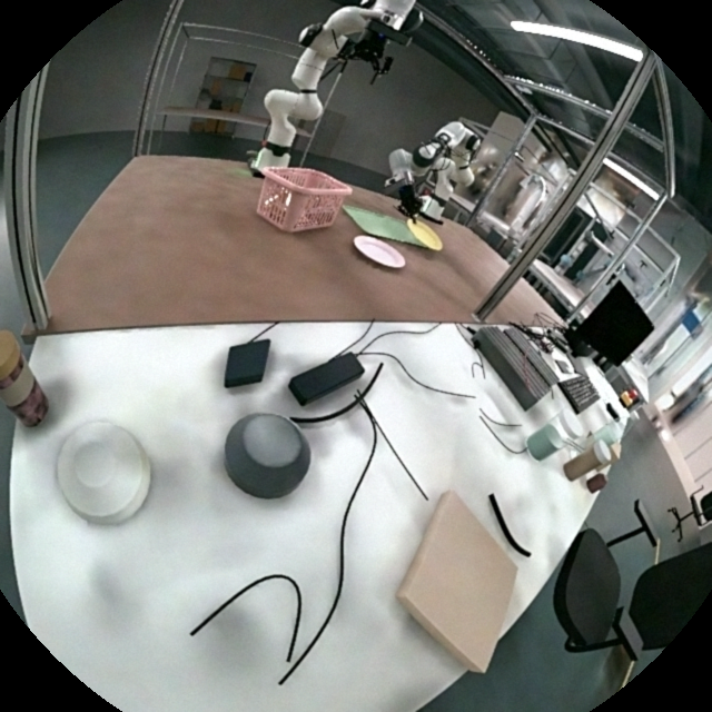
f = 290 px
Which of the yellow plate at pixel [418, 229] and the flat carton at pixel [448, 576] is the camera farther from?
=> The yellow plate
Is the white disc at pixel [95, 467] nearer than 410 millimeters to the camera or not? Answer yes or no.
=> Yes
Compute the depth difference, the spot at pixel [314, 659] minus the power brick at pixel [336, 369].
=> Approx. -292 millimeters
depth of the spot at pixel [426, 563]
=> Approx. 314 millimeters
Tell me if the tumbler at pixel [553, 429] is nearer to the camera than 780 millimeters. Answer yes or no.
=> Yes
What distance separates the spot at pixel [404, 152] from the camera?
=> Approx. 1082 millimeters
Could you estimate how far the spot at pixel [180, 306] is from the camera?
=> Approx. 464 millimeters
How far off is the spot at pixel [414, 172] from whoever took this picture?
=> Approx. 1132 millimeters
